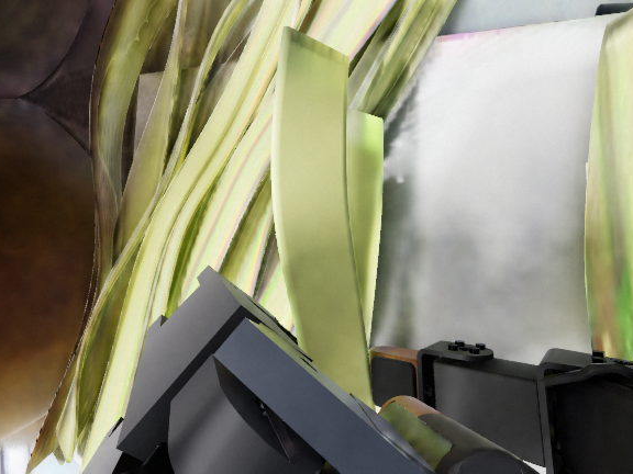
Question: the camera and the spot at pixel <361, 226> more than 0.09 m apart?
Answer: Yes.

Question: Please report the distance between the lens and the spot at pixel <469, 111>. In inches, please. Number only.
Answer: 5.8

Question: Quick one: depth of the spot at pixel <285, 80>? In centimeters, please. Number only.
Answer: 10.6

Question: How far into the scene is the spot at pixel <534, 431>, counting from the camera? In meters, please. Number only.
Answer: 0.098

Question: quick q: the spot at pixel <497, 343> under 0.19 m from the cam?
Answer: Yes.

